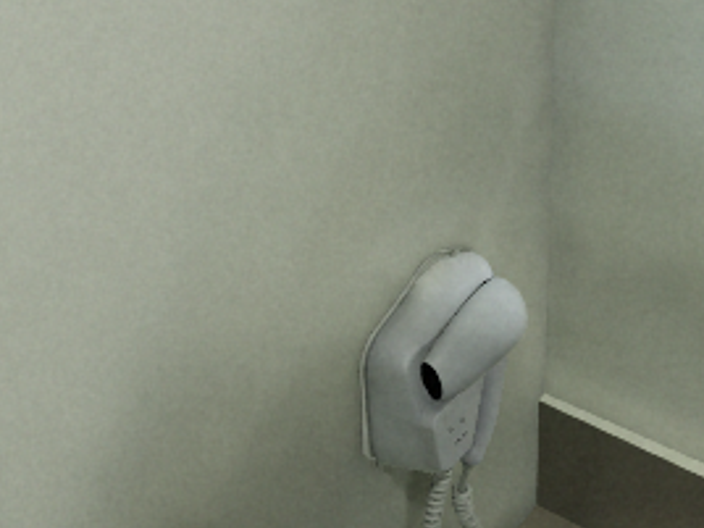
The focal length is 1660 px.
the white hair dryer near (461, 342) distance to camera (m) = 1.57
the white wall fixture near (416, 418) distance from the white hair dryer near (461, 342) (m) = 0.08
depth reading for the white coiled cord near (429, 524) (m) = 1.73
